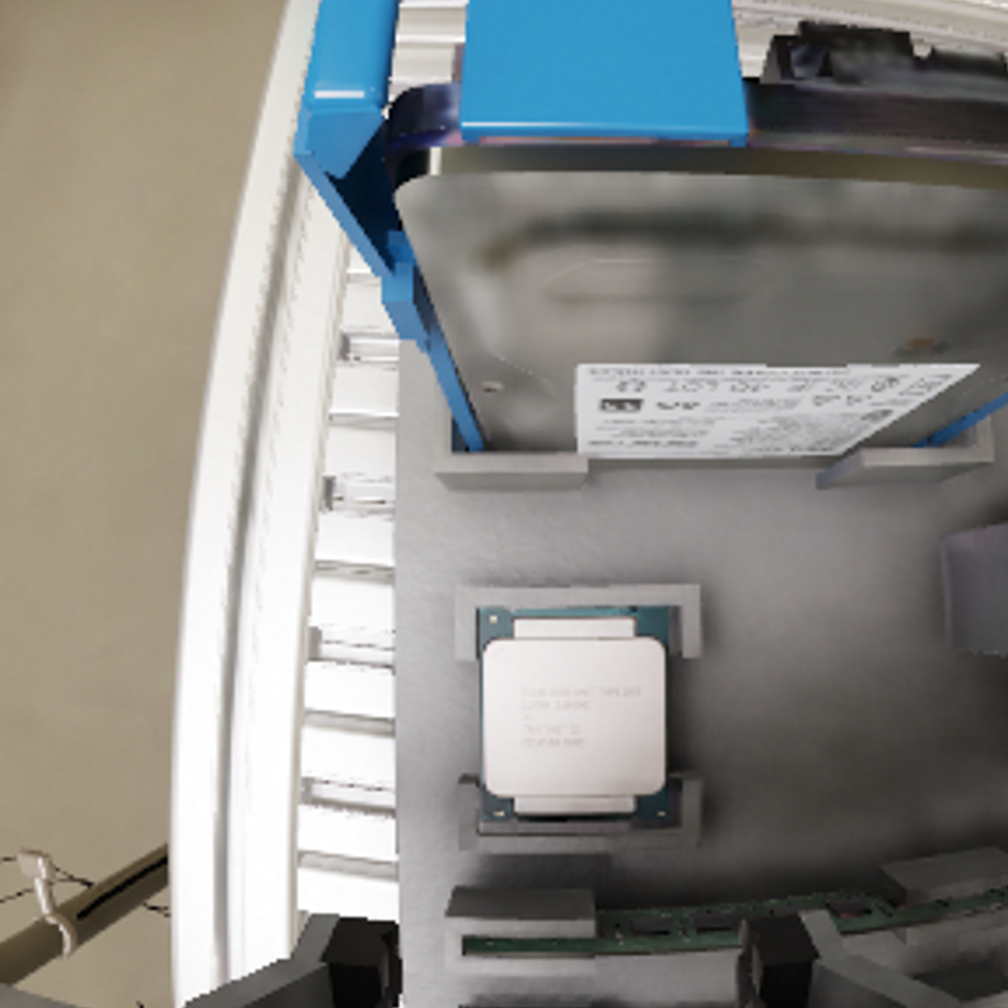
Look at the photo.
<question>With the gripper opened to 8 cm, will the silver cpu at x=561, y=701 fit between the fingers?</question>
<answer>yes</answer>
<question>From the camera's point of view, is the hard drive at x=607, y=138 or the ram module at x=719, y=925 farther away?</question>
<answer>The ram module is further away.</answer>
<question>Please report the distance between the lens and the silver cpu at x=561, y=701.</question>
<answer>Roughly 19 cm.</answer>
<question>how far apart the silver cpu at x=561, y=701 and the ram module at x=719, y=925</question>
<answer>Estimated: 7 cm.</answer>
